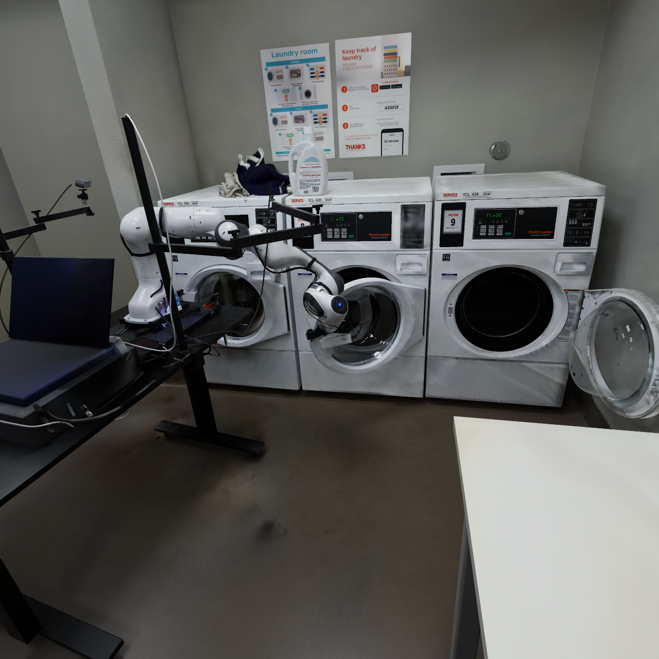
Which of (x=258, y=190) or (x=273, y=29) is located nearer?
(x=258, y=190)

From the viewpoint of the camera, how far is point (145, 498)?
5.910 ft

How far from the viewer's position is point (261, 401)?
240.0cm

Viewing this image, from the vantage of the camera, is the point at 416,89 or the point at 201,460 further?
the point at 416,89

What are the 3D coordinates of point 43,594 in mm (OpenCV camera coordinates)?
(-1004, 932, 1437)

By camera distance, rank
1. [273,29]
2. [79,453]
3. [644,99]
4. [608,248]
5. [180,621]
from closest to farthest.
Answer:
[180,621]
[644,99]
[608,248]
[79,453]
[273,29]

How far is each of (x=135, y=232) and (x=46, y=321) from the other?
0.39m

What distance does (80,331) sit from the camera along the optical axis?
4.002 ft

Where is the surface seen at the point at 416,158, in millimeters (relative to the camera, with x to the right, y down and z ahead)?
(531, -1042, 2490)

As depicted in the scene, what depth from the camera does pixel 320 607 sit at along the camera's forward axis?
4.412 ft

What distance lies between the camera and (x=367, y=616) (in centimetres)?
131.2

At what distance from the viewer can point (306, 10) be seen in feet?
7.41

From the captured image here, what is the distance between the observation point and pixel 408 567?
4.750 feet

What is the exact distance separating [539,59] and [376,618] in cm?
269.5

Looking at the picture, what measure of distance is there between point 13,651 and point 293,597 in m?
0.88

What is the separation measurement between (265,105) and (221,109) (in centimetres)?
29.3

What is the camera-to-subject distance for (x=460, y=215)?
5.993ft
